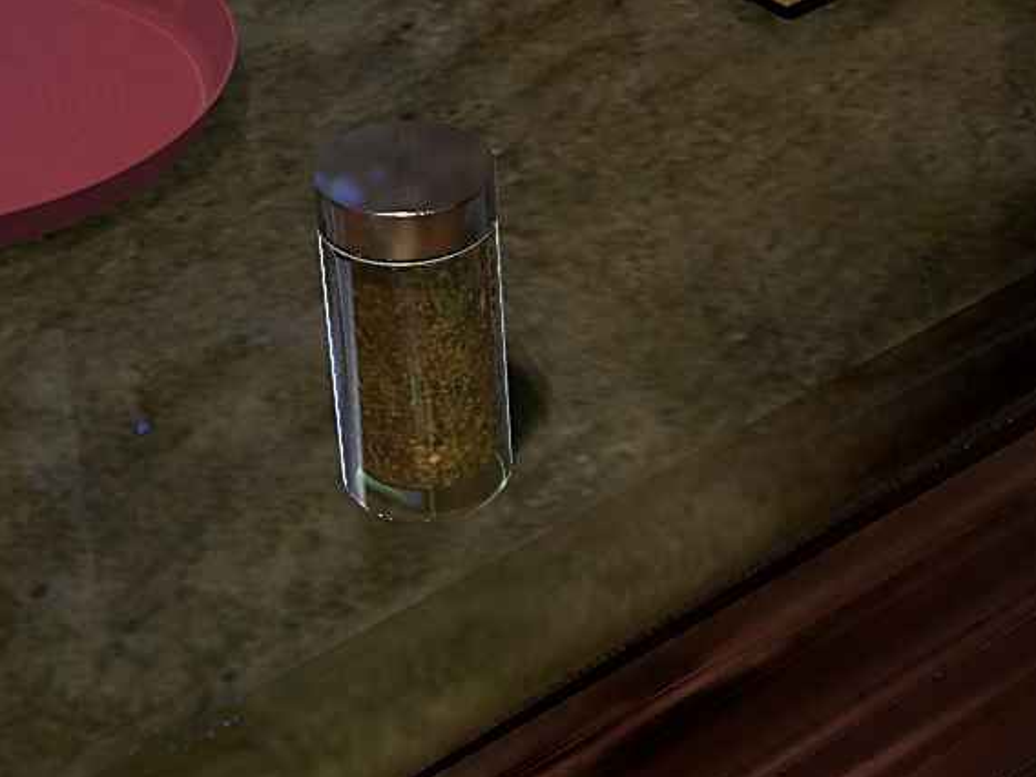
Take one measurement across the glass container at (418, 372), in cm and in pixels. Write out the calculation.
Actual size ≈ 4.3 cm
Edges: (333, 380), (506, 364)
Size in the image = √((506 − 333)² + (380 − 364)²) = 174 px
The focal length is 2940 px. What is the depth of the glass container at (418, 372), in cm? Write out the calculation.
Distance = focal length × actual size / size in the image = 2940 × 4.3 / 174 = 72.7 cm
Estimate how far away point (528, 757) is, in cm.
76.5
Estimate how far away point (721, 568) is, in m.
0.745
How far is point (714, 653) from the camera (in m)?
0.797
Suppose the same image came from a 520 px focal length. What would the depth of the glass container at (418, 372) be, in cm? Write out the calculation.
Distance = focal length × actual size / size in the image = 520 × 4.3 / 174 = 12.9 cm
